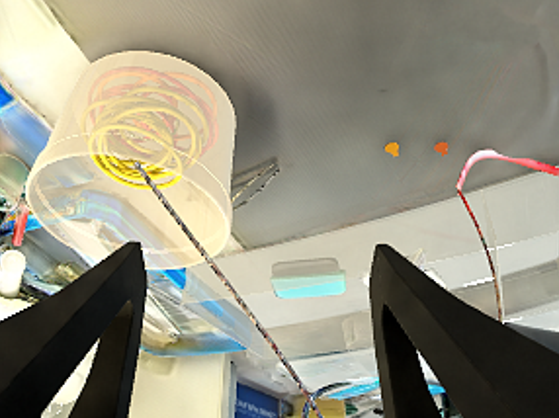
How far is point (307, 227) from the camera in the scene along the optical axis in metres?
0.241

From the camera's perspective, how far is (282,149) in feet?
0.638

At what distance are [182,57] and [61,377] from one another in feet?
0.382

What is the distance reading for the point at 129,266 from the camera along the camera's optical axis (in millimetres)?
105

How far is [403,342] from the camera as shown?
10.5 centimetres

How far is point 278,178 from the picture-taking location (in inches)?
8.26

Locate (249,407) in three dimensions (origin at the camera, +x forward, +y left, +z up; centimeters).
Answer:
(48.6, 3.0, -20.6)

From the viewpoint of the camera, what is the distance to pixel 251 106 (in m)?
0.175

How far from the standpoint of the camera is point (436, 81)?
0.165 meters

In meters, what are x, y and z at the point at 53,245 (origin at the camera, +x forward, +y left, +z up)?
(0.257, 0.126, -0.023)

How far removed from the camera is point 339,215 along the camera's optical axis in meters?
0.233

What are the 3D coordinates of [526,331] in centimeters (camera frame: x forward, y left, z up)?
(28.0, -15.5, -8.0)

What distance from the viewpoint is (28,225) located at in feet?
0.712
